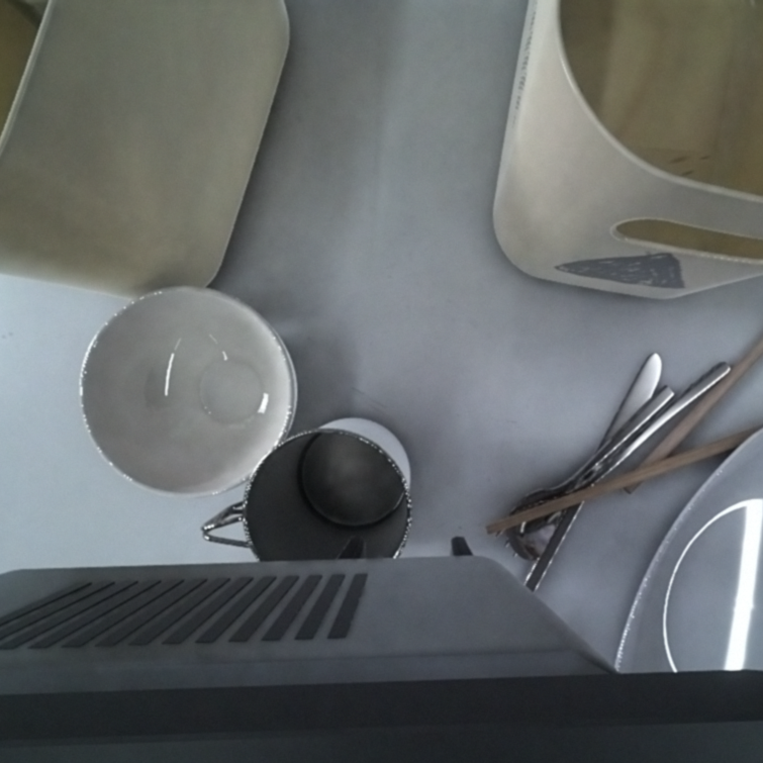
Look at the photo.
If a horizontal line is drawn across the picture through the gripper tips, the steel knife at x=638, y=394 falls above it.
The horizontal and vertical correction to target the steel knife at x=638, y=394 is 0.16 m to the right and 0.04 m up.
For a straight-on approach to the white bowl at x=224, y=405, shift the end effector 0.13 m to the left and 0.04 m up.
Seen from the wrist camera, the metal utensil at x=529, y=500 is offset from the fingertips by 0.08 m to the right.
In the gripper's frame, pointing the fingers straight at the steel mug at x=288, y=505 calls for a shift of 0.08 m to the left and 0.02 m down.
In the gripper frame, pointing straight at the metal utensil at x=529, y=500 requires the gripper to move down.
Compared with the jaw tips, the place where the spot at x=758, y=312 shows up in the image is higher.
